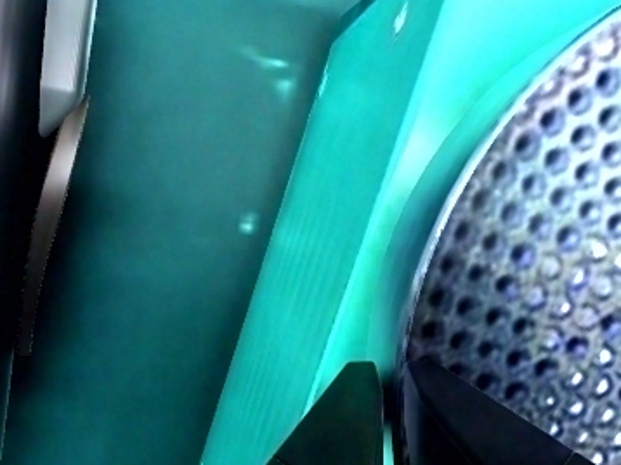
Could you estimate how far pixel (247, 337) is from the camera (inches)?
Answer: 8.1 in or so.
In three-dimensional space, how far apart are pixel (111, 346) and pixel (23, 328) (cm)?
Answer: ~3.2 cm
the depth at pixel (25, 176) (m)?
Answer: I'd estimate 0.184 m.
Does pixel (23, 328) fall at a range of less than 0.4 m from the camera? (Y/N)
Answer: Y
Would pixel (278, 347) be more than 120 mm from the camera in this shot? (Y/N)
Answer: Y
